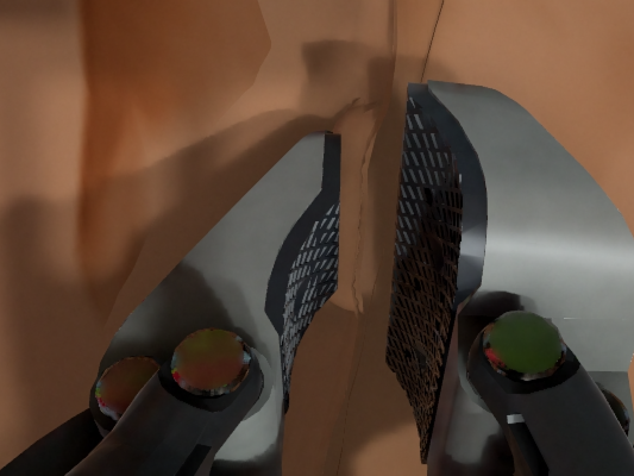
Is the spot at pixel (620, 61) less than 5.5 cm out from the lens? no
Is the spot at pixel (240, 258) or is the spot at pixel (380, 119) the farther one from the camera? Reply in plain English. Out of the spot at pixel (240, 258) and the spot at pixel (380, 119), the one further from the camera is the spot at pixel (380, 119).
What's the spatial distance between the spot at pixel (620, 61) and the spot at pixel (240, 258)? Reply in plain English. Straight-line distance, the spot at pixel (620, 61) to the spot at pixel (240, 258): 6.9 cm.
